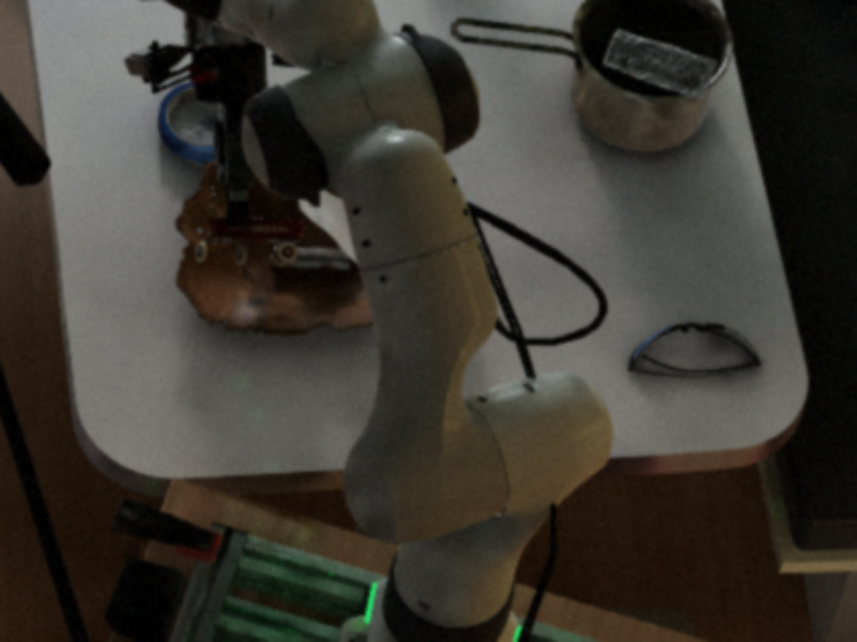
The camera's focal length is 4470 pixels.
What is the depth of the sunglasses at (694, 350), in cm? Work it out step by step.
True span ≈ 12.7 cm
Edges: (633, 350), (753, 350)
Span in pixels = 753 - 633 = 120 px
Depth = focal length × true span / span in pixels = 4470 × 12.7 / 120 = 473.1 cm
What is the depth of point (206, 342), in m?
4.555
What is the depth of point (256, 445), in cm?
448.5
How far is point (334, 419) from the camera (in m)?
4.510
